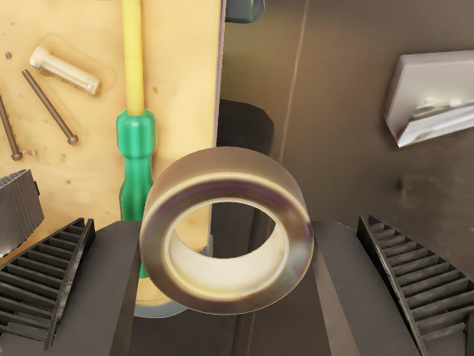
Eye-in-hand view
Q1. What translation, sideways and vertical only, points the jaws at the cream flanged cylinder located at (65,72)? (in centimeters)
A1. Needs 8.7 cm left and 0.9 cm up to point at the cream flanged cylinder located at (65,72).

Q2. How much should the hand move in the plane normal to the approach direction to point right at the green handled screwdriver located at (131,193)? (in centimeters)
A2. To line the gripper up with the green handled screwdriver located at (131,193) in its own frame, it should move 5.2 cm left and 6.0 cm down.

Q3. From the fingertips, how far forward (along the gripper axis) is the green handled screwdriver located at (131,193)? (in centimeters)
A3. Still 10.7 cm.

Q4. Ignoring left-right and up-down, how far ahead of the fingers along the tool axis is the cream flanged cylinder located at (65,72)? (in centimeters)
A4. Still 12.6 cm.

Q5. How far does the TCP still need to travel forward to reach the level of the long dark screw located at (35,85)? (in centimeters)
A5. Still 13.7 cm.

